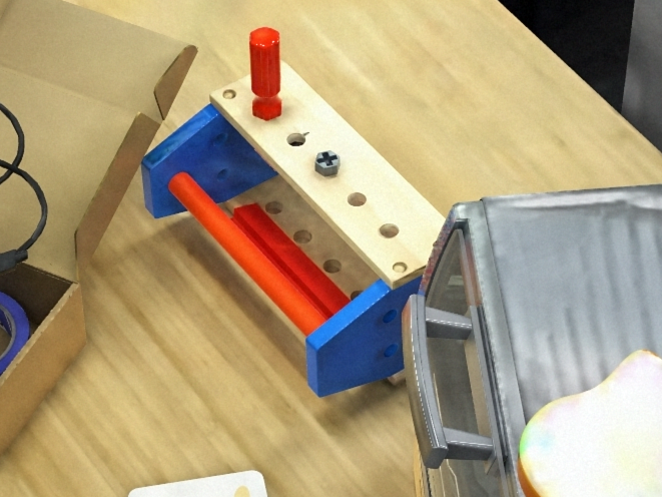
I need the actual distance from the red toy screwdriver at pixel (263, 44) to pixel (417, 203), not the on-screen one. I need it in metres. -> The red toy screwdriver at pixel (263, 44) and pixel (417, 203) are 0.17 m apart.
Distance of the red toy screwdriver at pixel (263, 44) from camera < 4 m? (yes/no) -> Yes
From where the camera sits, does pixel (584, 43) lie nearer than pixel (417, 203)? (yes/no) -> No
